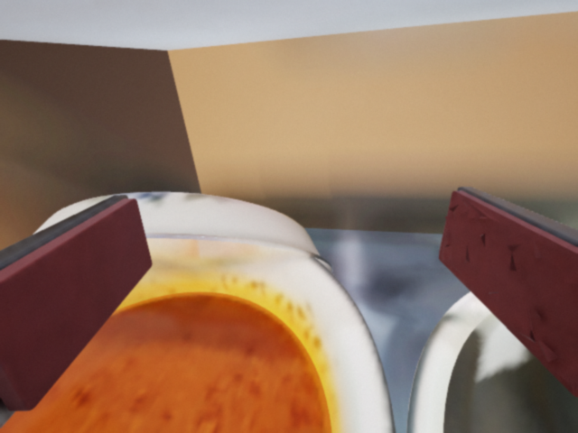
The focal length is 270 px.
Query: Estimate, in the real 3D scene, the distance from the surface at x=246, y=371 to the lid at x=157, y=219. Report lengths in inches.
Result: 3.8 in
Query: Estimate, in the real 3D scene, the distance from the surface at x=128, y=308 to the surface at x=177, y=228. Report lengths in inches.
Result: 4.6 in
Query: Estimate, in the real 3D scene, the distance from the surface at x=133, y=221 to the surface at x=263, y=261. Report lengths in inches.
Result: 4.5 in
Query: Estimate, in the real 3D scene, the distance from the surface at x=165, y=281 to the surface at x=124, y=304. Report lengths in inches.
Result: 1.3 in
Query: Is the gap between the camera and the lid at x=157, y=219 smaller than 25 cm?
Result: Yes
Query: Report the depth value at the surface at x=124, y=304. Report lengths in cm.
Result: 20.0 cm
